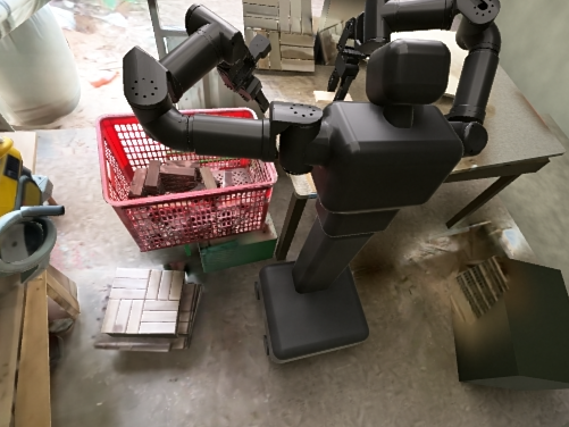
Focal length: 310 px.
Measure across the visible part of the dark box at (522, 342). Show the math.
True size ≈ 69.7 cm
Edge pixels: (513, 259), (528, 390)
Apparent size = sqrt((528 - 513)^2 + (390 - 259)^2) = 132 px
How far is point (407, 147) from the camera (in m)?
0.671
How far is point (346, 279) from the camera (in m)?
1.561
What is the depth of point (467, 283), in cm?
182.6
